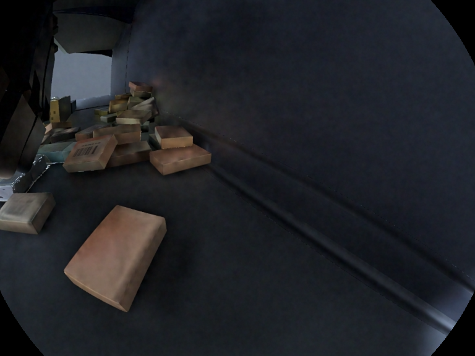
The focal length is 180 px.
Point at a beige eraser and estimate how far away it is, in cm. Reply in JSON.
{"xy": [35, 208], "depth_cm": 4.9}
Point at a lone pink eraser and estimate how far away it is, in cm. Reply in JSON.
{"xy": [138, 233], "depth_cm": 5.9}
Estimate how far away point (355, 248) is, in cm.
7.2
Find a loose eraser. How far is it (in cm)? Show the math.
Position in the image: (182, 155)
Endpoints: (152, 164), (210, 152)
Apparent size = √((210 − 152)² + (164 − 152)²) = 59 px
True size ≈ 4.4 cm
Distance = focal length × true size / apparent size = 180 × 4.4 / 59 = 13.4 cm
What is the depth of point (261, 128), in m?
0.10
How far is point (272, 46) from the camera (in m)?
0.08
